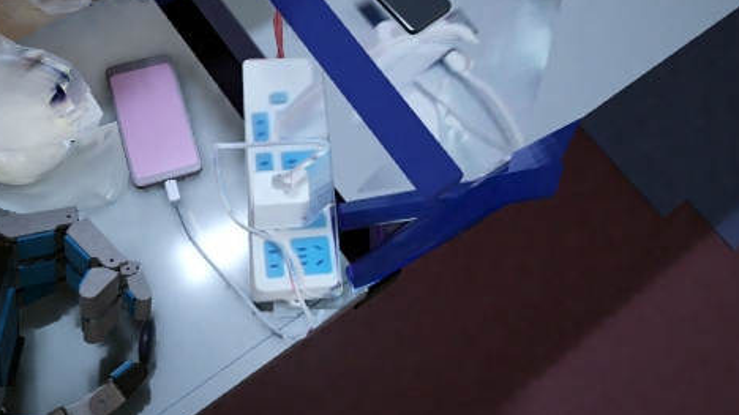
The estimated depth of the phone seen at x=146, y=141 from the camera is 74.6 cm.
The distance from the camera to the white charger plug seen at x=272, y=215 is 66.7 cm.
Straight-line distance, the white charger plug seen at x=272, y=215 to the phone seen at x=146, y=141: 16.0 cm.
